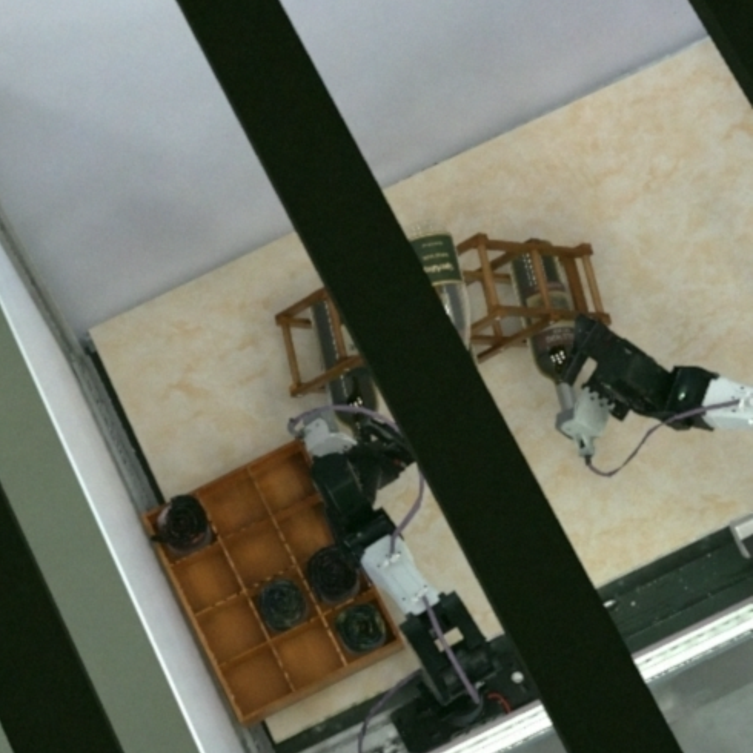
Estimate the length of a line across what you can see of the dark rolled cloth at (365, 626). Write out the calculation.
True size ≈ 6.4 cm
Edges: (341, 639), (380, 619)
Size in the image = √((380 - 341)² + (639 - 619)²) = 44 px
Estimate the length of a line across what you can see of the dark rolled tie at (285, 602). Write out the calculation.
True size ≈ 6.5 cm
Edges: (262, 614), (302, 595)
Size in the image = √((302 - 262)² + (614 - 595)²) = 44 px
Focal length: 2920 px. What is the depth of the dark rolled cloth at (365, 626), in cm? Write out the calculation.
Depth = focal length · true size / size in the image = 2920 · 6.4 / 44 = 424.7 cm
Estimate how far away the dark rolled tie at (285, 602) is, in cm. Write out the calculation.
Depth = focal length · true size / size in the image = 2920 · 6.5 / 44 = 431.4 cm
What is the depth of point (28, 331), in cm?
363.5
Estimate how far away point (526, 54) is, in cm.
433.5
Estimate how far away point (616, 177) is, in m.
4.486
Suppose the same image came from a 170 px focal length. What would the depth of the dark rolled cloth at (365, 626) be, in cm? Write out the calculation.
Depth = focal length · true size / size in the image = 170 · 6.4 / 44 = 24.7 cm
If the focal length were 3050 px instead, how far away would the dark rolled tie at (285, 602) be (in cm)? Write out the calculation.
Depth = focal length · true size / size in the image = 3050 · 6.5 / 44 = 450.6 cm
